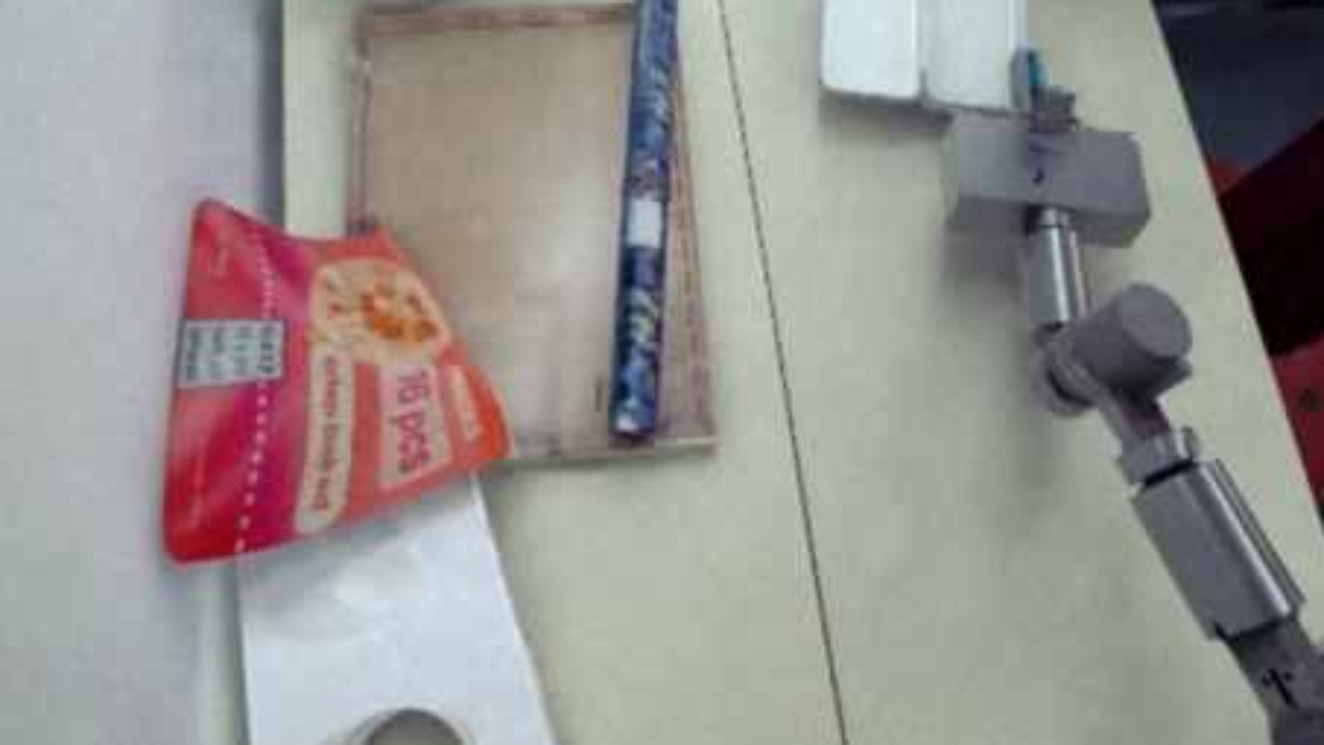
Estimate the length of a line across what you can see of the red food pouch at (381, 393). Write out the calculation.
Physical span ≈ 20.5 cm
Endpoints: (172, 379), (496, 402)
Apparent span = √((496 − 172)² + (402 − 379)²) = 325 px
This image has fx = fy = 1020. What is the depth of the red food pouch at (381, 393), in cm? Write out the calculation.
Distance = focal length × physical span ÷ apparent span = 1020 × 20.5 ÷ 325 = 64.3 cm
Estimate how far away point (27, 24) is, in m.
0.528
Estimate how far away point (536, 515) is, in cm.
77.0
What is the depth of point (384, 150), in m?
0.845
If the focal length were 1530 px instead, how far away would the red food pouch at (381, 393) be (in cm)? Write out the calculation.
Distance = focal length × physical span ÷ apparent span = 1530 × 20.5 ÷ 325 = 96.5 cm
